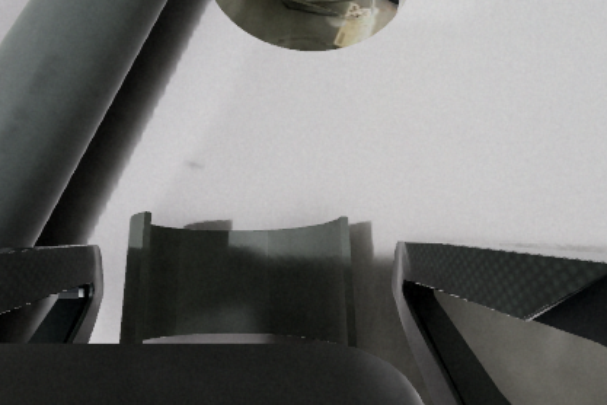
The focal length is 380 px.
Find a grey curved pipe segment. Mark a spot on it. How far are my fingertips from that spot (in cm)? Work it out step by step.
Where the fingertips would meet: pixel (250, 273), depth ≈ 9.9 cm
Grey curved pipe segment: pixel (182, 283), depth ≈ 11.0 cm
Forward = object depth - fingertip depth = 11.0 - 9.9 = 1.1 cm
Right of the fingertips ≈ -2.0 cm
Down from the fingertips ≈ 0.6 cm
Total distance = √(forward² + right² + down²) = √(1.1² + (-2.0)² + 0.6²) = 2.4 cm
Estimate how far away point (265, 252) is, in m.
0.115
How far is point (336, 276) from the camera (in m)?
0.094
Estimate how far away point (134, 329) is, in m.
0.079
